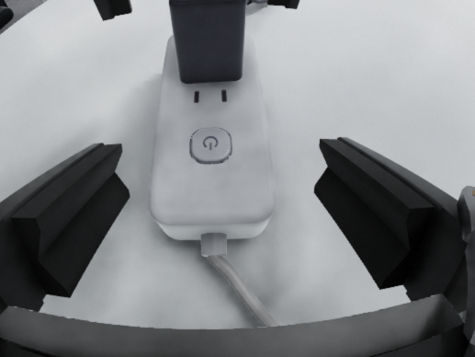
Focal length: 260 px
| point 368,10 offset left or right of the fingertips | 6 inches to the right |
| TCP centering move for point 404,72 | 6 inches to the right, 2 inches up |
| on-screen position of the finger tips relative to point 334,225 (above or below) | above |
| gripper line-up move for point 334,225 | 2 inches to the right, 1 inch down |
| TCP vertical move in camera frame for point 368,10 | up |
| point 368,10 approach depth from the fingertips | 7 inches |
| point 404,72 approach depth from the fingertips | 4 inches |
